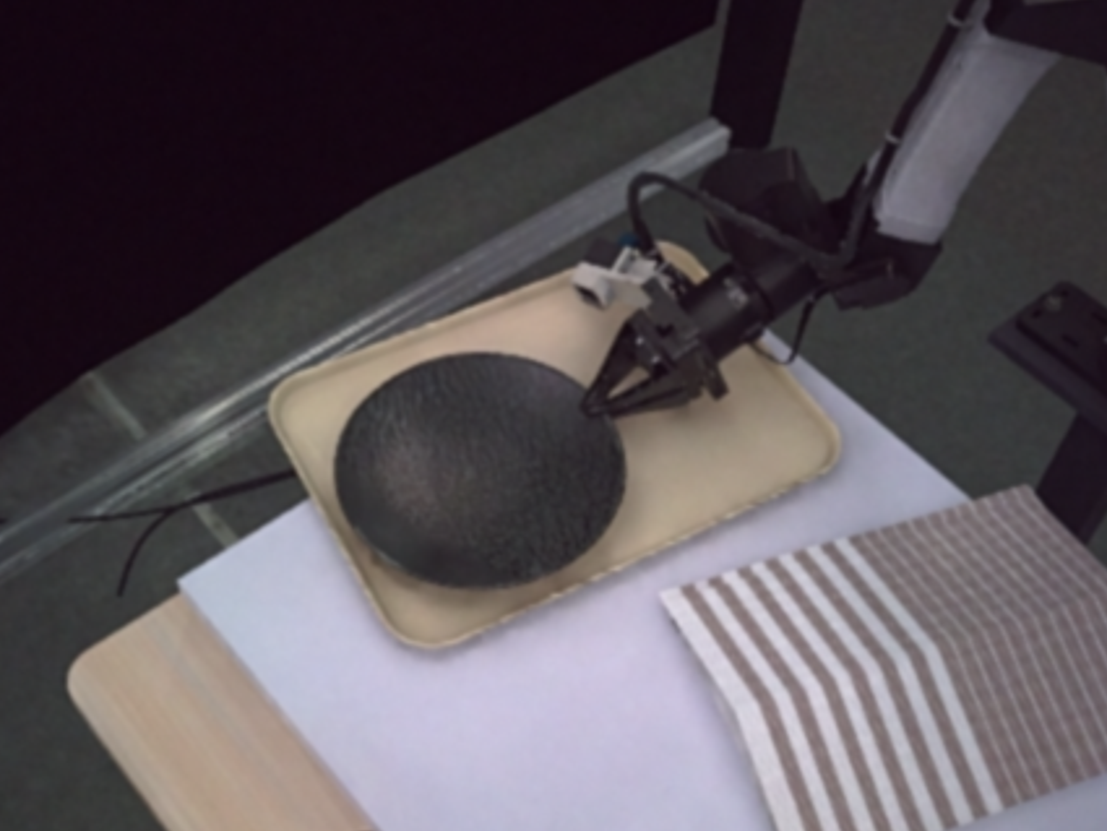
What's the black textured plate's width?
8.2 inches.
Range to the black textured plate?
42.0 inches.
